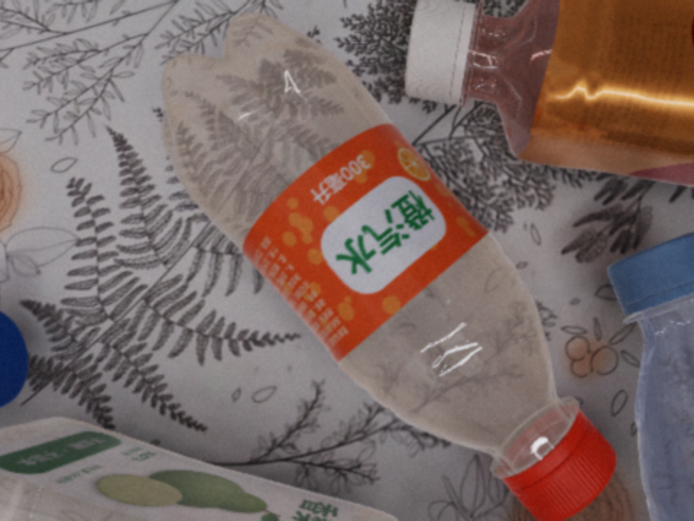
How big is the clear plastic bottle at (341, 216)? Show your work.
True size ≈ 14.2 cm
Opposite edges: (203, 55), (556, 467)
Size in pixels = √((556 − 203)² + (467 − 55)²) = 543 px
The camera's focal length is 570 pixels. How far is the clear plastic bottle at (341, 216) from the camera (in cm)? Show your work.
Distance from the camera = focal length × true size / size in pixels = 570 × 14.2 / 543 = 14.9 cm
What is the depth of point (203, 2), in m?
0.21
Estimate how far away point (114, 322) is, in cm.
19.8
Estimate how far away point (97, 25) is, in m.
0.21
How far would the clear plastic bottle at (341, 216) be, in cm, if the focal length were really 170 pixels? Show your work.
Distance from the camera = focal length × true size / size in pixels = 170 × 14.2 / 543 = 4.4 cm
